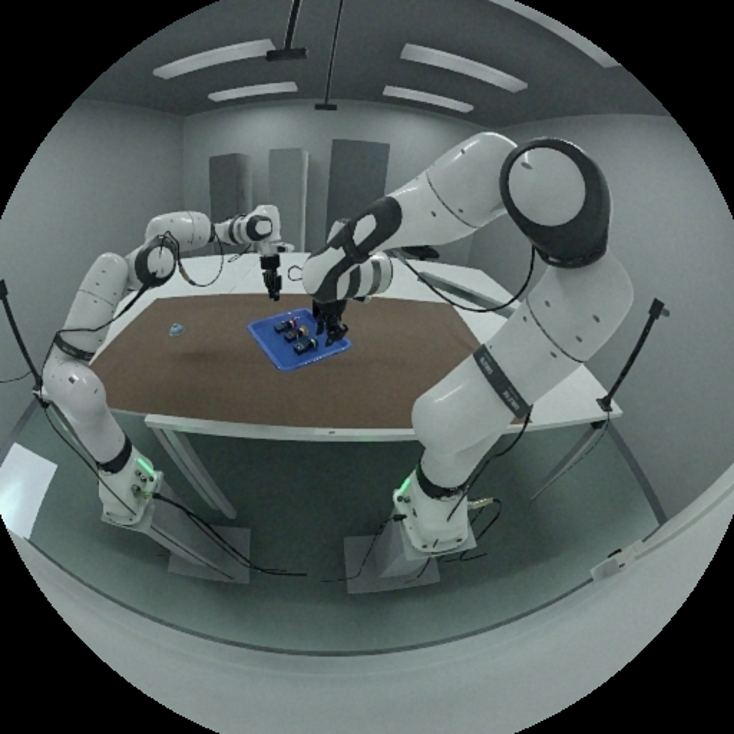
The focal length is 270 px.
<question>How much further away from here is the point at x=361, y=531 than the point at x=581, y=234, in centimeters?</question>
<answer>about 94.9 cm</answer>
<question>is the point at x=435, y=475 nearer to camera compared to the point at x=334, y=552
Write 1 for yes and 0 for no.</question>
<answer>1</answer>
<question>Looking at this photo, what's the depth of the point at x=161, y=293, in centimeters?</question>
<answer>about 120.2 cm</answer>
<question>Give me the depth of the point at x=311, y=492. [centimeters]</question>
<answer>about 123.4 cm</answer>
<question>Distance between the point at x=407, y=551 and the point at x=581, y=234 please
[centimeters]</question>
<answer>about 63.4 cm</answer>
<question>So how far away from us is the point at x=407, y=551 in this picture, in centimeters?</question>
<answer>about 50.8 cm</answer>
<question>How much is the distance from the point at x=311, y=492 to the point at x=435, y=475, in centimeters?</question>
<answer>about 94.0 cm</answer>
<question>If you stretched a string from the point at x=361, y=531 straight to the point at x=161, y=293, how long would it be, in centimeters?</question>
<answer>about 164.6 cm</answer>
